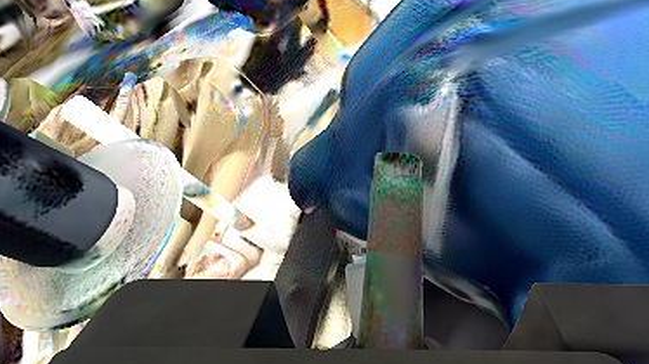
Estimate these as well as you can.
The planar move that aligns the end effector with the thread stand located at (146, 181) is 132 millimetres left and 22 millimetres up.
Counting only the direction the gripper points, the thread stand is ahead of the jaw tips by 93 millimetres.
